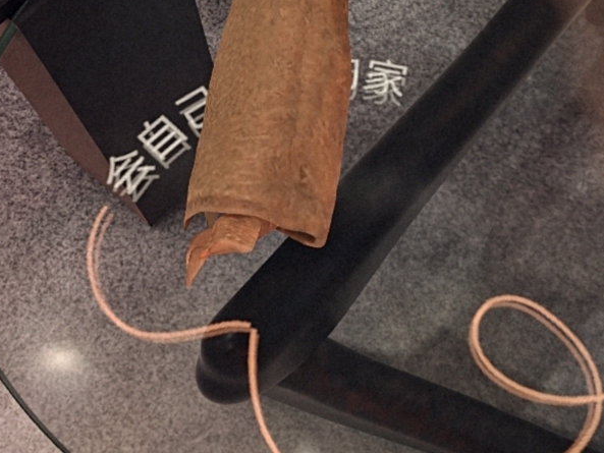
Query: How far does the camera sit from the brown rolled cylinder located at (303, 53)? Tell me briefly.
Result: Close to 38.4cm.
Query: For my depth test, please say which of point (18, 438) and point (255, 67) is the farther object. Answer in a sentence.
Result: Point (18, 438) sits farther back.
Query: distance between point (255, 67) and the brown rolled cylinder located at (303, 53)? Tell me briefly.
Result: Looks like 2.7cm.
